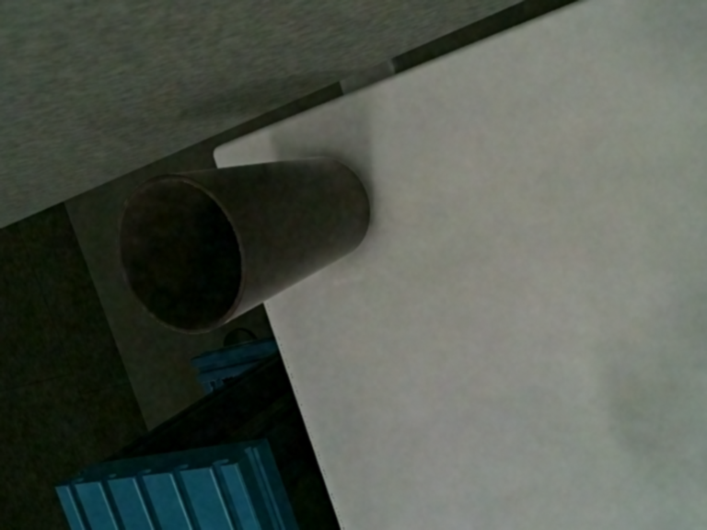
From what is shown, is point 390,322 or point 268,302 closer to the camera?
point 390,322

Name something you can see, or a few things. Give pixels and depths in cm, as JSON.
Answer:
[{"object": "tall dark brown cup", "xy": [177, 233], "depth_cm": 37.7}]

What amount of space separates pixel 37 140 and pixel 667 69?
0.31 m

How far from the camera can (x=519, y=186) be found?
0.40m

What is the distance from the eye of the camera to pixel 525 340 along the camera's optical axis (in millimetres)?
419

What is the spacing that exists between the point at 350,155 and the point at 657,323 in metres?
0.21

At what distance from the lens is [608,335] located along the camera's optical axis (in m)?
0.40

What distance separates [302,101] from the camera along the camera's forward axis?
1095 millimetres

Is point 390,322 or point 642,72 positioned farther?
point 390,322

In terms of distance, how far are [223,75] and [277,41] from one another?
0.04 metres

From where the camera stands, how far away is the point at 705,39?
342 mm

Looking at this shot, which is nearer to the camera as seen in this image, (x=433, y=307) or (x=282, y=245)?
(x=282, y=245)

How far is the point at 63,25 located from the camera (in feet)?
0.64

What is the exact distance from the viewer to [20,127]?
28.8 cm

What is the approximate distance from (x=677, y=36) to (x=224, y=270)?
0.886 feet

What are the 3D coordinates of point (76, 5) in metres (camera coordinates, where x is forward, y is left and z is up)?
(0.184, 0.074, 0.069)

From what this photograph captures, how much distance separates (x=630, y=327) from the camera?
1.279 feet

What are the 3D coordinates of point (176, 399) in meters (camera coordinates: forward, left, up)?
(1.367, 0.350, -0.267)
